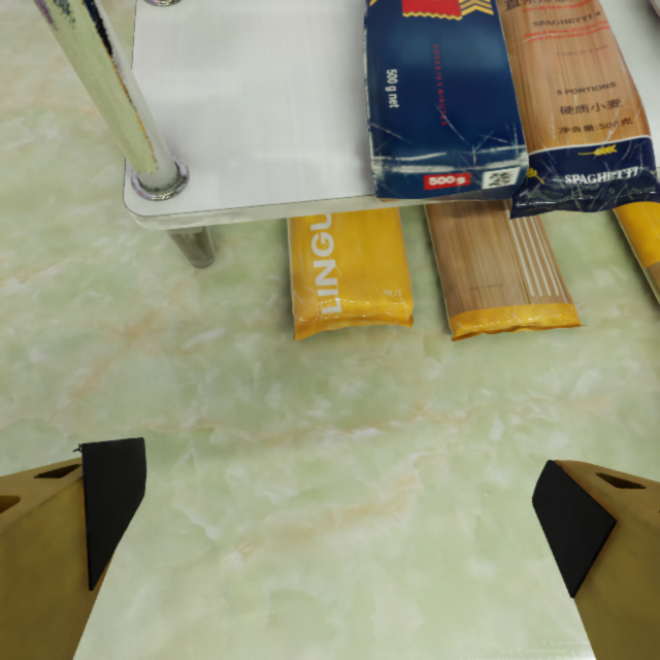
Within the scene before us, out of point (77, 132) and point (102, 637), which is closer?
point (102, 637)

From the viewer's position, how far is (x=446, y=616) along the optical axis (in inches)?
8.66

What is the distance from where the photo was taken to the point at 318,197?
21.5cm

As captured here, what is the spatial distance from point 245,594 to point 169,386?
0.422ft

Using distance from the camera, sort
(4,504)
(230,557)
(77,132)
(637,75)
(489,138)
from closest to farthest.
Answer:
(4,504), (489,138), (230,557), (637,75), (77,132)

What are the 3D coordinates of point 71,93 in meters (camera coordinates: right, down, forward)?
(-0.220, -0.201, 0.344)

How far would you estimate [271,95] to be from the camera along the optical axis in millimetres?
241

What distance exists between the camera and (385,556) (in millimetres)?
229

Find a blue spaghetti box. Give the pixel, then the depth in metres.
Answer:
[435,154], 0.192 metres

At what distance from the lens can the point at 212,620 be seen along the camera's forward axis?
0.22 meters

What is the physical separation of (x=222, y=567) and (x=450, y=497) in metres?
0.14

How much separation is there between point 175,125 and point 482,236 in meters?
0.20

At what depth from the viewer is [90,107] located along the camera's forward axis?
33.9 cm

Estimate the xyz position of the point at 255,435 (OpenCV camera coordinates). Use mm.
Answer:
(-46, 66, 251)

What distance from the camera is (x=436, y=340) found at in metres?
0.28

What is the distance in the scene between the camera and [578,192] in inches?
7.96

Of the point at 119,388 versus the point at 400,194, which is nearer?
the point at 400,194

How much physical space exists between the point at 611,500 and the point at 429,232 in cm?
26.1
